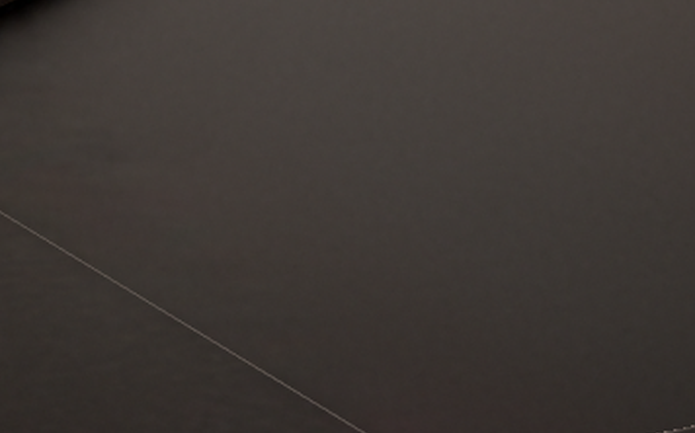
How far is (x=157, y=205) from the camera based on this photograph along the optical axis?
0.365m

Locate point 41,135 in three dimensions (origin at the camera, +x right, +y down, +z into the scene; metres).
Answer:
(-0.031, -0.008, 0.384)

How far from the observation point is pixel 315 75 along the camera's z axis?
40.9 centimetres

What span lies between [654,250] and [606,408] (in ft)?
0.138

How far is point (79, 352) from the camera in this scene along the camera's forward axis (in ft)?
1.067

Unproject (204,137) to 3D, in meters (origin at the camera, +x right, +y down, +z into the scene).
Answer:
(-0.015, -0.008, 0.386)

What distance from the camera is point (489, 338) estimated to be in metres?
0.334

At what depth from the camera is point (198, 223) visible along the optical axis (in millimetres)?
360

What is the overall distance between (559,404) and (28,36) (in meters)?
0.119

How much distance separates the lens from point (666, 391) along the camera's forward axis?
324mm

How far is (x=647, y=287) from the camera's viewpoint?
0.348 meters

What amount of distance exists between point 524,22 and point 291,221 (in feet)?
0.258

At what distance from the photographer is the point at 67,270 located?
1.132 ft

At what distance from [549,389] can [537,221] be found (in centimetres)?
4.5

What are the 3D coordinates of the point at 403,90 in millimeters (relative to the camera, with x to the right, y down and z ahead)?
(6, -14, 405)

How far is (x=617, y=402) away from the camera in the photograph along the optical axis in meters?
0.320
